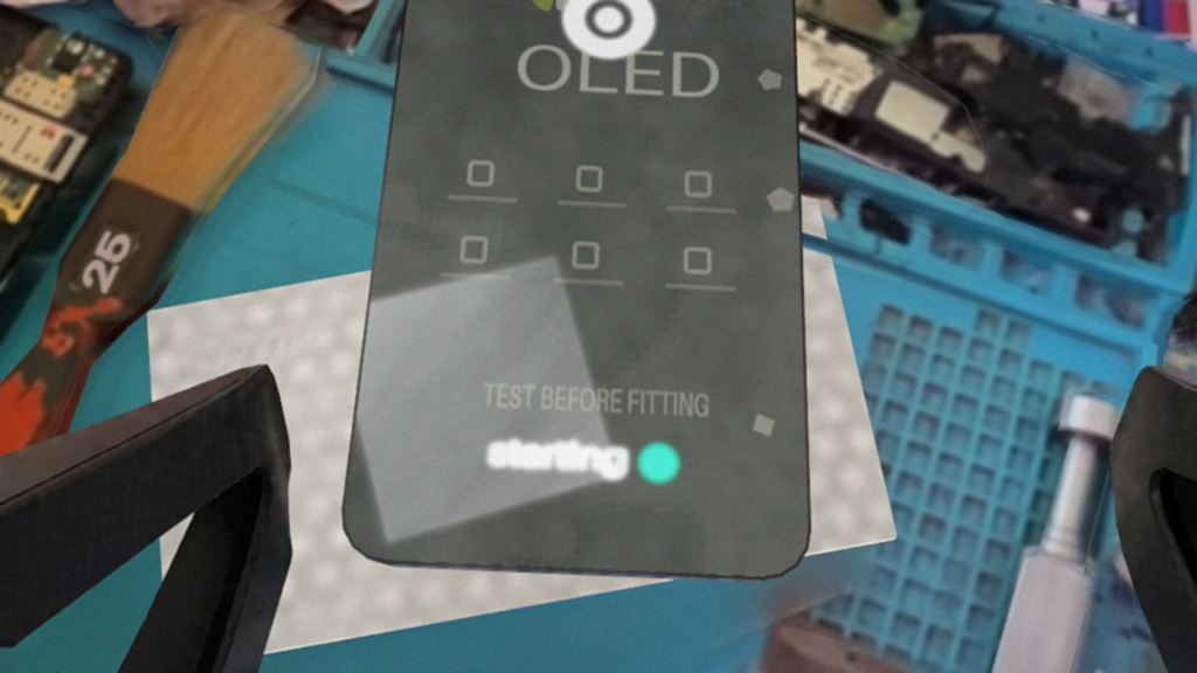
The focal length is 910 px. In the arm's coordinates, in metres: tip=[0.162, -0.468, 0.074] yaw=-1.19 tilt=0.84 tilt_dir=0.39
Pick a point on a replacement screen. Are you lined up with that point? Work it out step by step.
Replacement screen: at (609, 375)
Spot straight below the gripper: (671, 473)
Offset right in the picture ~ -0.010 m
Offset up in the picture ~ 0.016 m
Picture right, in the arm's axes = (cos(yaw), sin(yaw)) = (cos(-1.19), sin(-1.19)) = (0.372, -0.928)
Picture up, in the arm's axes = (-sin(yaw), cos(yaw)) = (0.928, 0.372)
Move = offset right * picture right + offset up * picture up = -0.010 * (0.372, -0.928) + 0.016 * (0.928, 0.372) = (0.011, 0.015) m
Target = tip + move = (0.162, -0.468) + (0.011, 0.015) = (0.173, -0.453) m
Distance to move = sqrt(0.011**2 + 0.015**2) = 0.019 m
Lined up (within 0.02 m)? 0.019 < 0.02, so yes
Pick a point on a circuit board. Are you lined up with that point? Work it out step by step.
Circuit board: at (914, 119)
Spot straight below the gripper: (671, 473)
Offset right in the picture ~ 0.074 m
Offset up in the picture ~ 0.106 m
Picture right, in the arm's axes = (cos(yaw), sin(yaw)) = (cos(-1.19), sin(-1.19)) = (0.372, -0.928)
Picture up, in the arm's axes = (-sin(yaw), cos(yaw)) = (0.928, 0.372)
Move = offset right * picture right + offset up * picture up = 0.074 * (0.372, -0.928) + 0.106 * (0.928, 0.372) = (0.126, -0.029) m
Target = tip + move = (0.162, -0.468) + (0.126, -0.029) = (0.288, -0.497) m
Distance to move = sqrt(0.126**2 + (-0.029)**2) = 0.129 m
Lined up (within 0.02 m)? 0.129 >= 0.02, so no
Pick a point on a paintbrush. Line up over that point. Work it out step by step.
Paintbrush: at (221, 105)
Spot straight below the gripper: (671, 473)
Offset right in the picture ~ -0.116 m
Offset up in the picture ~ 0.112 m
Picture right, in the arm's axes = (cos(yaw), sin(yaw)) = (cos(-1.19), sin(-1.19)) = (0.372, -0.928)
Picture up, in the arm's axes = (-sin(yaw), cos(yaw)) = (0.928, 0.372)
Move = offset right * picture right + offset up * picture up = -0.116 * (0.372, -0.928) + 0.112 * (0.928, 0.372) = (0.061, 0.149) m
Target = tip + move = (0.162, -0.468) + (0.061, 0.149) = (0.223, -0.319) m
Distance to move = sqrt(0.061**2 + 0.149**2) = 0.161 m
Lined up before the move (within 0.02 m)? 0.161 >= 0.02, so no
